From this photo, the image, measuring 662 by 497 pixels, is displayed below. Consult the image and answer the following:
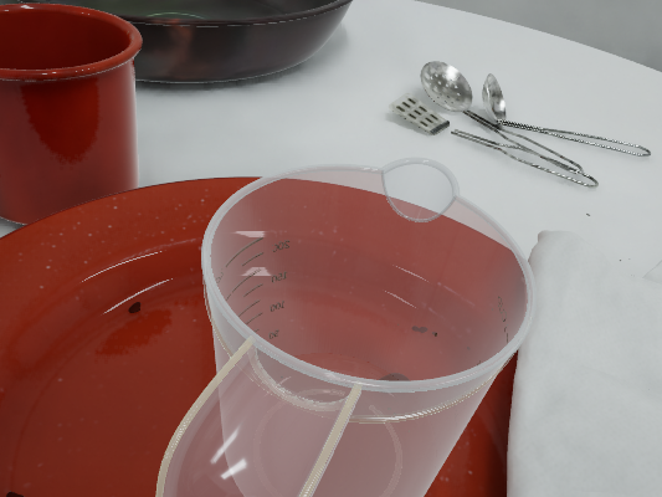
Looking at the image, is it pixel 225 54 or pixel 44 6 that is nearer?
pixel 44 6

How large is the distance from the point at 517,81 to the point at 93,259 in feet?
1.348

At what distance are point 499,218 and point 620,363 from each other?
6.14 inches

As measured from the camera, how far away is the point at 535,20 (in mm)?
1007

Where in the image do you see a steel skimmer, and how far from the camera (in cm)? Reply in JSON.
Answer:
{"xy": [453, 76], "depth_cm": 50.1}

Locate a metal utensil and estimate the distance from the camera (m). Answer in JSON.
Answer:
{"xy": [429, 124], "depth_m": 0.453}

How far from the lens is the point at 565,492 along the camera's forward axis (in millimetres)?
186

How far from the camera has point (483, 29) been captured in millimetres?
660

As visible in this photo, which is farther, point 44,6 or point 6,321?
point 44,6

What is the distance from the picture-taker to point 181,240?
0.281m

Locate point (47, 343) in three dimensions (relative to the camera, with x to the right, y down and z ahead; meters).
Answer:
(-0.103, 0.034, 0.239)

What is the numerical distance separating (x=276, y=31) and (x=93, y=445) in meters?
0.319

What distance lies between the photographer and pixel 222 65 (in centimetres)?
45.2

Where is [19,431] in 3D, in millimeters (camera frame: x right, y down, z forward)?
(-101, 59, 214)

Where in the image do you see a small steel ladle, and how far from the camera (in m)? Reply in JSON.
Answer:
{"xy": [492, 96], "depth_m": 0.480}

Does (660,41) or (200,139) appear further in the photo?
(660,41)

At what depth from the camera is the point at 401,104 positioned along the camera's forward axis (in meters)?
0.462

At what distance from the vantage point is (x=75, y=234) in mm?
267

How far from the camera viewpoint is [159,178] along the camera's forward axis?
1.206 feet
